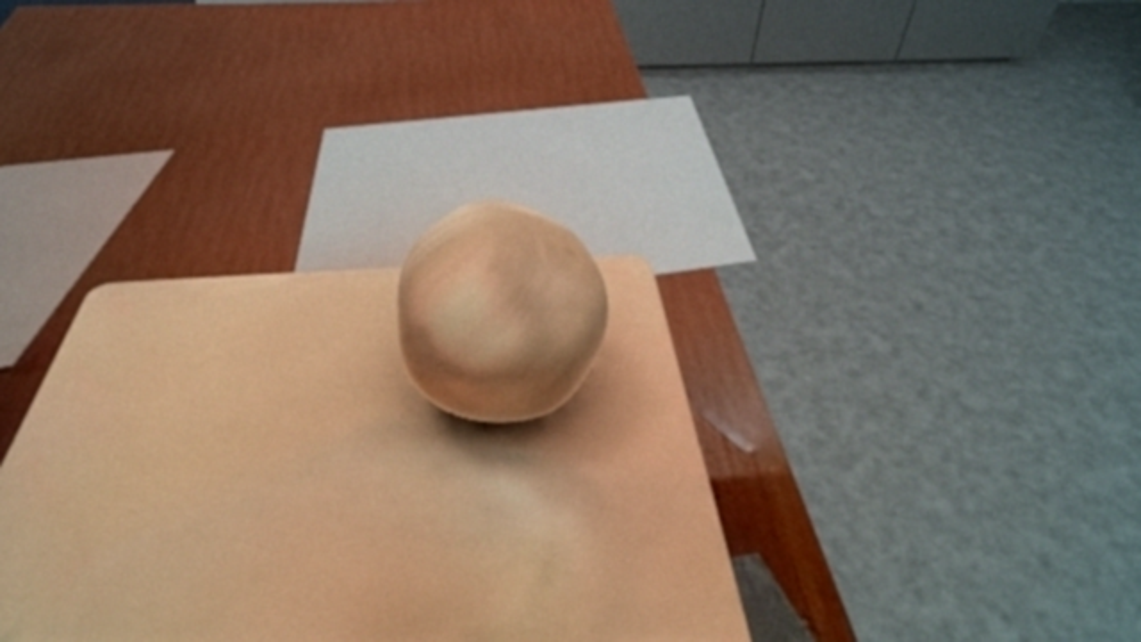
Operator: Quick one: is the beige ball under 10 cm wide?
Robot: Yes.
Operator: How far away from the viewer does the beige ball sit in cm? Round it.
Robot: 17 cm from the camera.
